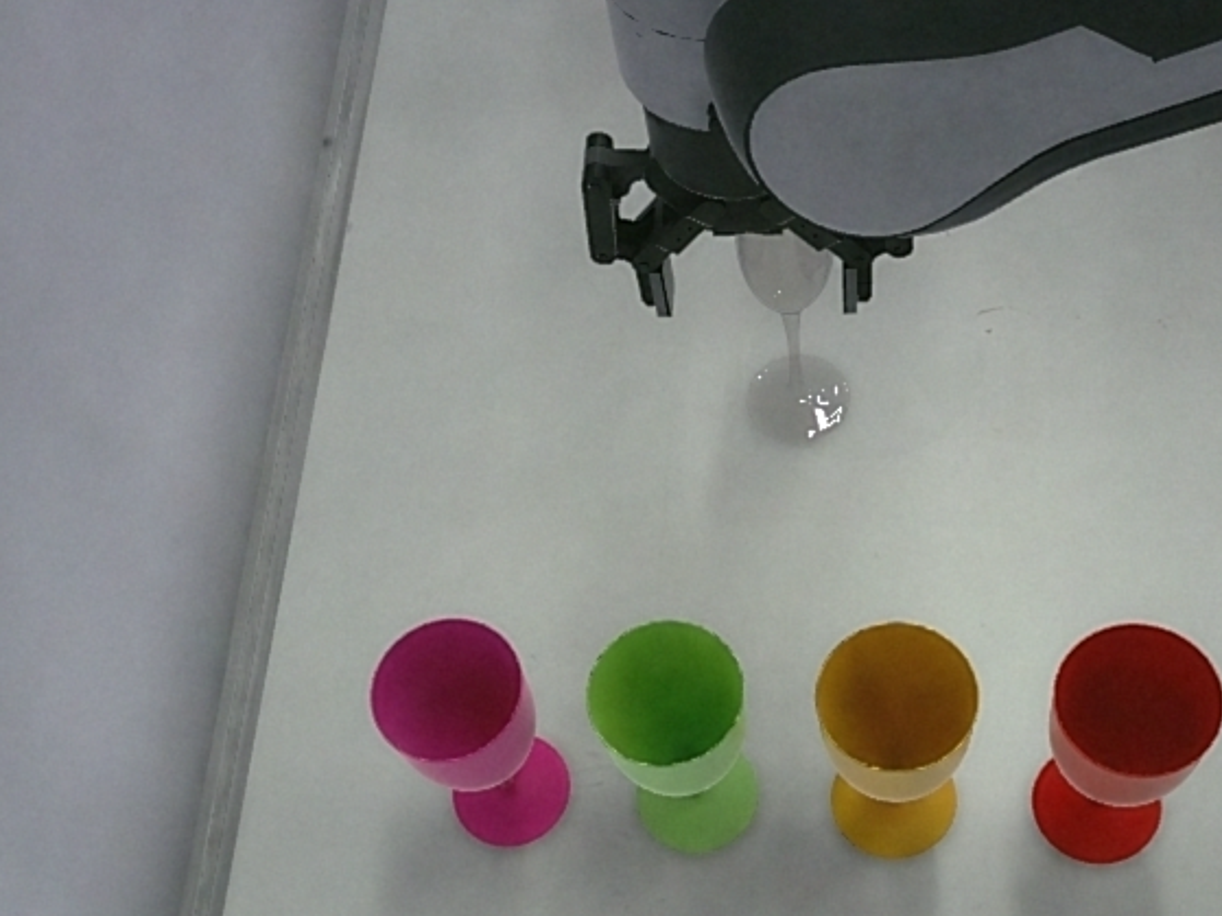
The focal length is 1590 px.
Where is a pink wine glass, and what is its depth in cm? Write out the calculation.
Location: (447, 722)
Endpoints: (426, 777), (528, 685)
Apparent size = sqrt((528 - 426)^2 + (777 - 685)^2) = 137 px
Physical size ≈ 7.6 cm
Depth = focal length * physical size / apparent size = 1590 * 7.6 / 137 = 88.2 cm
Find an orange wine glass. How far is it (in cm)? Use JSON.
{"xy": [890, 711], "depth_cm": 89.8}
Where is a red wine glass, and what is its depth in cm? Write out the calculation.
Location: (1135, 683)
Endpoints: (1051, 699), (1181, 782)
Apparent size = sqrt((1181 - 1051)^2 + (782 - 699)^2) = 154 px
Physical size ≈ 7.7 cm
Depth = focal length * physical size / apparent size = 1590 * 7.7 / 154 = 79.5 cm
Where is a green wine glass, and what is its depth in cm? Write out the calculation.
Location: (678, 705)
Endpoints: (619, 767), (745, 704)
Apparent size = sqrt((745 - 619)^2 + (767 - 704)^2) = 141 px
Physical size ≈ 7.5 cm
Depth = focal length * physical size / apparent size = 1590 * 7.5 / 141 = 84.6 cm
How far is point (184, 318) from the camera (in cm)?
103.4
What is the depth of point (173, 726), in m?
1.031
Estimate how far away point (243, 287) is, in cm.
112.6
